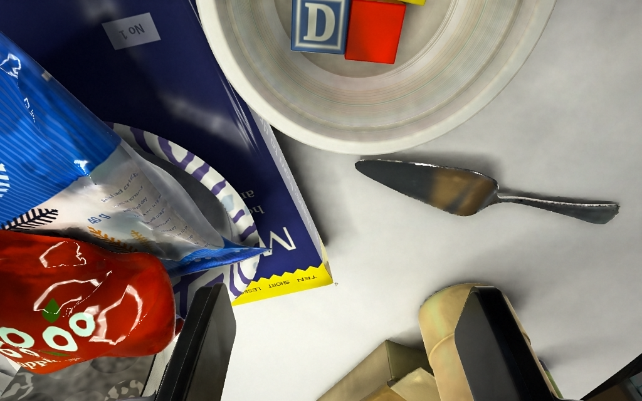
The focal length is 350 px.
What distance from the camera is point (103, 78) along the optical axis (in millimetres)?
184

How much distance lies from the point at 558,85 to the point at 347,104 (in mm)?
147

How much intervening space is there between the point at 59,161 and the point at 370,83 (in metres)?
0.168

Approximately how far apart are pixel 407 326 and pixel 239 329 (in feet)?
0.615

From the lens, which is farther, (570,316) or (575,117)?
(570,316)

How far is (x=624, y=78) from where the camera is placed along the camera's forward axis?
23.3cm

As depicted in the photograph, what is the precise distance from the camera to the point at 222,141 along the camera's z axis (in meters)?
0.206

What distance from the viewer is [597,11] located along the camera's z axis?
0.688ft

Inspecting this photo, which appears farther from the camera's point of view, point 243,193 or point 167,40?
point 243,193

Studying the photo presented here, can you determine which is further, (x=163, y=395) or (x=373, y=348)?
(x=373, y=348)

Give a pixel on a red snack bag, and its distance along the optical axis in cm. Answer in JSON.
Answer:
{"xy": [124, 296], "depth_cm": 17.3}

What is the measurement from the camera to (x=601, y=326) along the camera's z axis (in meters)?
0.393

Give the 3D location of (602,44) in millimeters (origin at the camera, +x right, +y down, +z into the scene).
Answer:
(176, -98, 220)

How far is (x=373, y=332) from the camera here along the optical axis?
1.305ft

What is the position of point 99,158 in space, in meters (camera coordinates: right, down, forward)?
(-0.086, -0.016, 0.137)

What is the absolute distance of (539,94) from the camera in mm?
239

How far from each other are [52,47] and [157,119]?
56 millimetres

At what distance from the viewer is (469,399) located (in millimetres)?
274

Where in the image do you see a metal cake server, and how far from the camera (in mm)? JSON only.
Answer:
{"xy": [448, 182], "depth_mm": 266}
